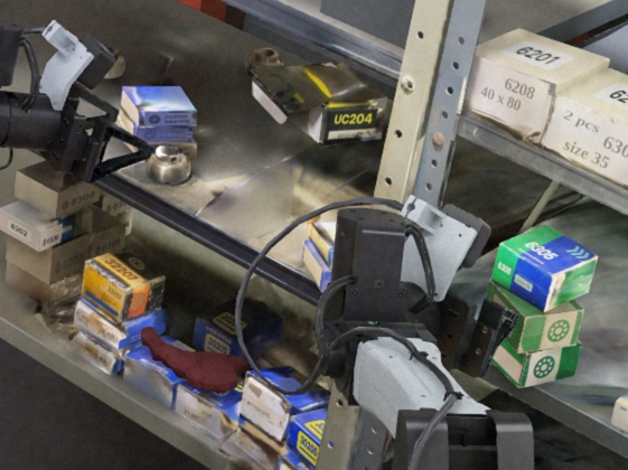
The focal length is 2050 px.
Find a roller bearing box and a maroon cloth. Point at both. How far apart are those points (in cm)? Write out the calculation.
Roller bearing box: pixel (137, 101), depth ≈ 225.1 cm
Maroon cloth: pixel (215, 370), depth ≈ 223.6 cm
Offset across the image ≈ 30.7 cm
Depth offset = 225.1 − 223.6 = 1.5 cm
Distance = √(offset across the image² + depth offset²) = √(30.7² + 1.5²) = 30.7 cm
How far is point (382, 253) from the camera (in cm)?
164.6
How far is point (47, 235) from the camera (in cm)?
240.2
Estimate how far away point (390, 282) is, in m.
1.651
